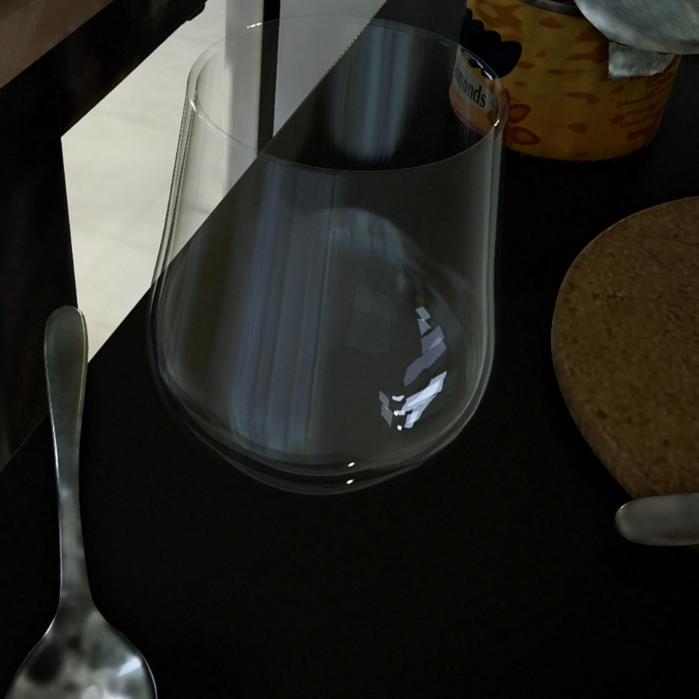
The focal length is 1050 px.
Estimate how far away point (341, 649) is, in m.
0.248
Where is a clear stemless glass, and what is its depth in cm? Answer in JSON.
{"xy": [360, 333], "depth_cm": 22.1}
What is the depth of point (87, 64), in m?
0.614
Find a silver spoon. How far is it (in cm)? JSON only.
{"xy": [63, 662], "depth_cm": 24.1}
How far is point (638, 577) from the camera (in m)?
0.265
